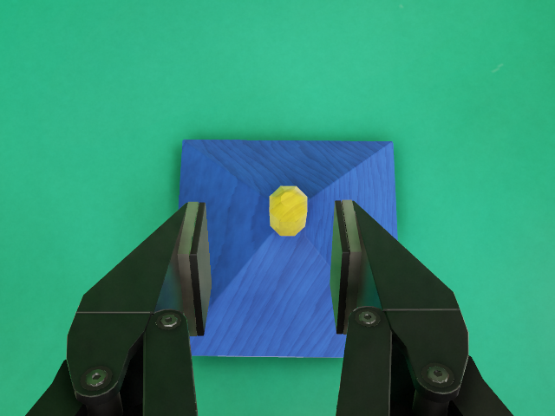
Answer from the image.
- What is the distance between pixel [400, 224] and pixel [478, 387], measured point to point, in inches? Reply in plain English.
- Straight-line distance, pixel [400, 224] to pixel [478, 387]: 7 in.
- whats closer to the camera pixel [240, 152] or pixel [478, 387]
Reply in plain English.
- For pixel [240, 152] versus pixel [478, 387], closer to the camera is pixel [478, 387].
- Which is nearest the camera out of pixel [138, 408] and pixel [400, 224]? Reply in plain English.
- In the depth comparison of pixel [138, 408] and pixel [400, 224], the closer one is pixel [138, 408].
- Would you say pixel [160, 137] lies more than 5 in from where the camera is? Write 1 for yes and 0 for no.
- 1
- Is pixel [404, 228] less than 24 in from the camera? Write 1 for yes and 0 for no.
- 1
